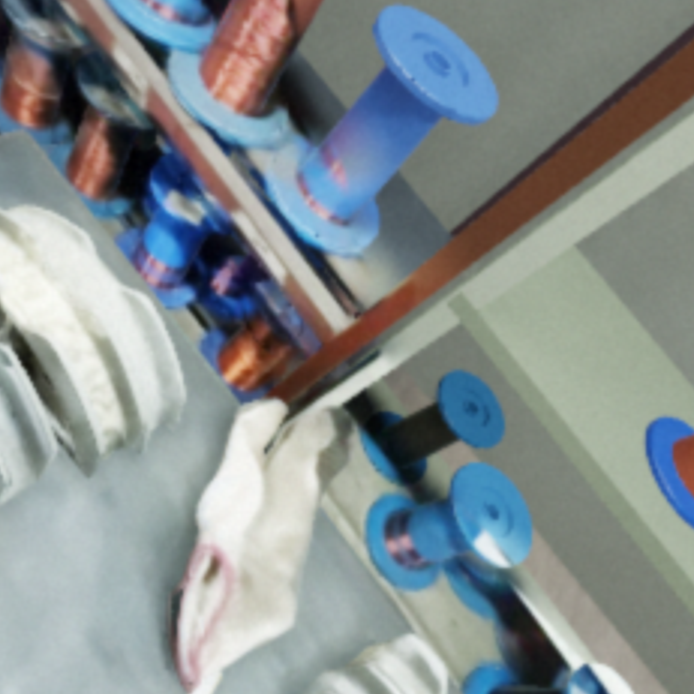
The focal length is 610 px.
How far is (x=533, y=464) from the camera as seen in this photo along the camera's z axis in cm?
191.5

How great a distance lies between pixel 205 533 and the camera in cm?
32.6

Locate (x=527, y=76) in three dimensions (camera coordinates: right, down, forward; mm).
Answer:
(369, -596, 1501)

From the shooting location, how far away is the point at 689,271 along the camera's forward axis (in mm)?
1507

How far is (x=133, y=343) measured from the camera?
0.33m

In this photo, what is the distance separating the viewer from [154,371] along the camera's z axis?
0.35m

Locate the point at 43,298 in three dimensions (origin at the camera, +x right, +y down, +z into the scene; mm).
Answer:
(-165, -26, 301)

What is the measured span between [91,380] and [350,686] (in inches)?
8.82

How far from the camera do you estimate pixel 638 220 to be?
1.51 m

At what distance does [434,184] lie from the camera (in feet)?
5.62

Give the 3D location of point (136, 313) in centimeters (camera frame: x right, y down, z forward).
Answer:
(-12.4, -1.8, 33.2)

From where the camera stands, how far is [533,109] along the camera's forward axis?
152.3 centimetres

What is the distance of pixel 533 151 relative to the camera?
5.117 ft
